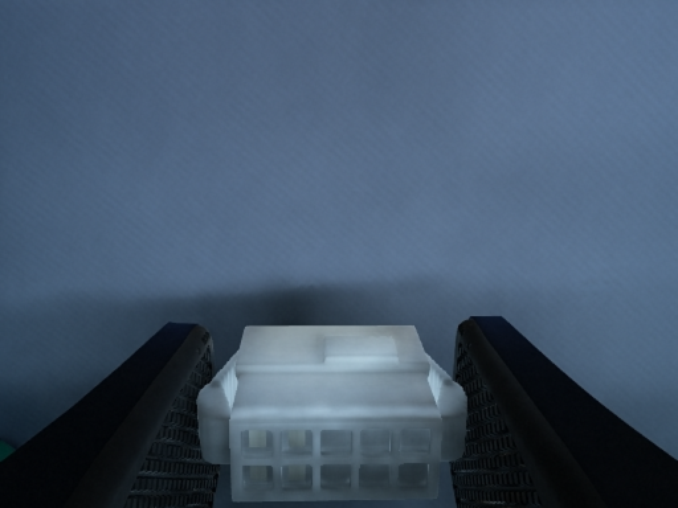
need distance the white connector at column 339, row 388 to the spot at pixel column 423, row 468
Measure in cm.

Looks like 1.3 cm.

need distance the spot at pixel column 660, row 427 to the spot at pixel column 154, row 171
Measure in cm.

Looks like 10.9 cm.

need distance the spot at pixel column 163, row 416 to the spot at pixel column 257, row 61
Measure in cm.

Looks like 6.6 cm.

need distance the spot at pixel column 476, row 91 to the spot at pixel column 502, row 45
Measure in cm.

Looks like 0.8 cm.

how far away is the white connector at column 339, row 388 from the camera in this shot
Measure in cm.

It's about 7.5 cm away.

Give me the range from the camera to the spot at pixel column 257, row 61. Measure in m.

It's about 0.110 m away.

